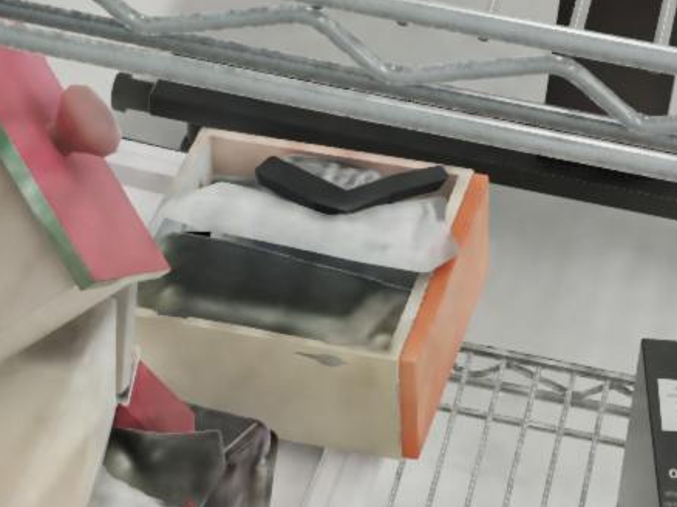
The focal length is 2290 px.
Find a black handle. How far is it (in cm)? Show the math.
Location: (427, 181)
Edges: (258, 183), (430, 192)
Size in pixels = sqrt((430 - 258)**2 + (192 - 183)**2) = 172 px
True size ~ 7.8 cm
Depth = focal length * true size / size in pixels = 2290 * 7.8 / 172 = 103.8 cm
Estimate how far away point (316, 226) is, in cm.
100.1
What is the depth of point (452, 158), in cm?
152.8
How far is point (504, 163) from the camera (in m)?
1.53
